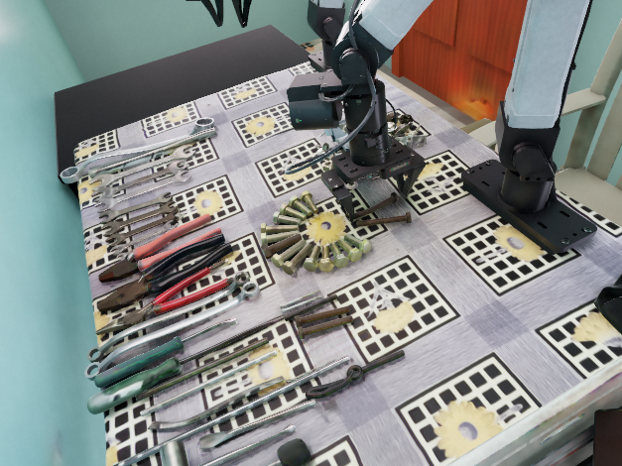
> Please report the distance between the lens and the green handled screwdriver at 147,379.
The camera sees the green handled screwdriver at 147,379 at a depth of 51.3 centimeters.
> please estimate depth for pixel 255,365
The estimated depth of pixel 255,365 from the camera is 52.8 centimeters.
> 26 centimeters — is the ring spanner at 107,346 closer than that to the camera?
no
> Compute the depth of the black handled pliers at 124,294 in camera coordinates.
From where the picture was taken, the black handled pliers at 124,294 is about 62.6 centimeters away.
> Which one is more distant from the lens: the red handled pliers at 152,308 or the steel rod at 145,411?
Between the steel rod at 145,411 and the red handled pliers at 152,308, the one that lies farther from the camera is the red handled pliers.
> Checking: how far is pixel 17,210 from my camera right now?
From the viewpoint of this photo, pixel 17,210 is 75.1 centimeters away.
